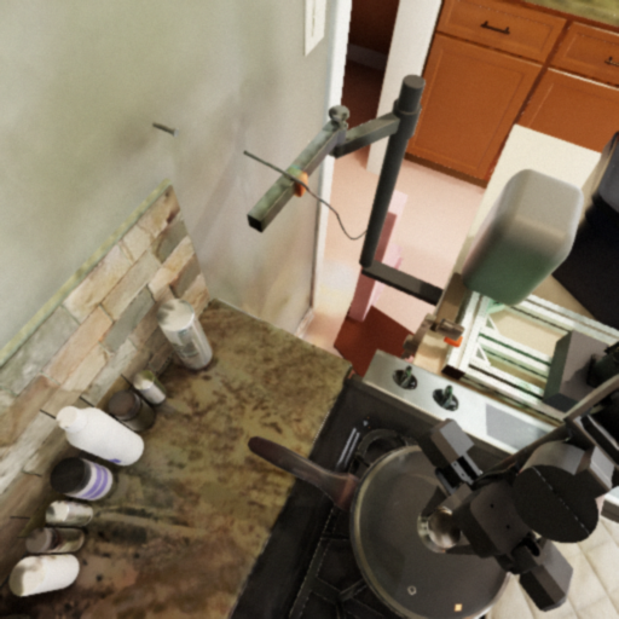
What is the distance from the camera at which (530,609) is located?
514mm

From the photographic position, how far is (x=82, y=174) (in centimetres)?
41.8

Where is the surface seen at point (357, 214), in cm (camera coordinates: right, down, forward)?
(24.1, -47.9, 210.4)

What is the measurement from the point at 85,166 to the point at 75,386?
0.909 feet

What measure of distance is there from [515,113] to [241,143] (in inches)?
61.65

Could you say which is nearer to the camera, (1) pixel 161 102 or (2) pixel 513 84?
(1) pixel 161 102

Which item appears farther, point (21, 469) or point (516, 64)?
point (516, 64)

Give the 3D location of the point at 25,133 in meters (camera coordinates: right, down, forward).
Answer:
(-0.237, -0.147, 0.348)

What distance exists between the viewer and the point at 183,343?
635 millimetres

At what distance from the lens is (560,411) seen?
2.533 ft

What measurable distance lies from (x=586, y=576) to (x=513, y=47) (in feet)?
5.726

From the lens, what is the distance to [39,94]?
345 millimetres

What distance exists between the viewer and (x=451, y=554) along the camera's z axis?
46.6 centimetres

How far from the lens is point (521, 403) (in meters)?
0.801

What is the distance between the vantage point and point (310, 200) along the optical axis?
1.145m

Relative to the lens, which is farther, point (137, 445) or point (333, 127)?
point (137, 445)

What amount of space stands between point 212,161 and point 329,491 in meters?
0.494
